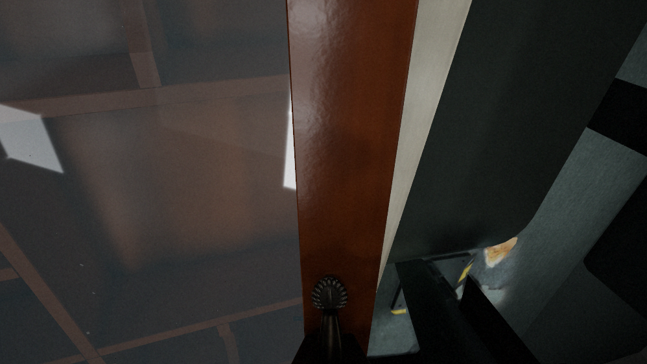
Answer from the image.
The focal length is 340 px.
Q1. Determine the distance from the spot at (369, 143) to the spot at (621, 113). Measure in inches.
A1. It's about 24.4 inches.

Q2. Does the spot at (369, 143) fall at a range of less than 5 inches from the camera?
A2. yes

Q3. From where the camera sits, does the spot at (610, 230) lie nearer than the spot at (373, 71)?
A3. no

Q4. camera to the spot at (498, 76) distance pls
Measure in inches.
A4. Roughly 15.7 inches.

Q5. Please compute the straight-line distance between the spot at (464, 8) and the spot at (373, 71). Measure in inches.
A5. Estimated: 5.9 inches.

